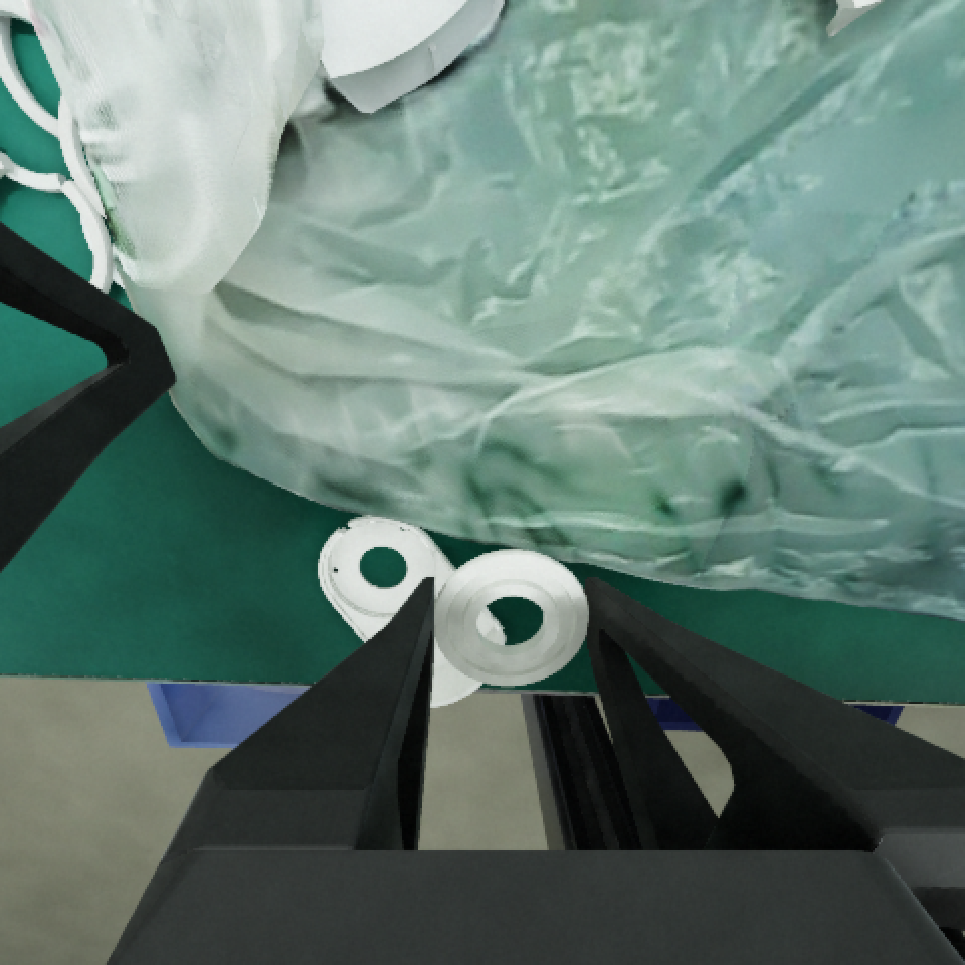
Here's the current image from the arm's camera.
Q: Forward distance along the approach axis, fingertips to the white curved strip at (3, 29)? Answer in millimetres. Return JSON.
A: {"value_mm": 75}
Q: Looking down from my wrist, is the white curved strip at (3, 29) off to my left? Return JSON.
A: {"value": true}
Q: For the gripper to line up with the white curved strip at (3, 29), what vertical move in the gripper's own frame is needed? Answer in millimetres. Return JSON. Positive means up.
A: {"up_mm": 152}
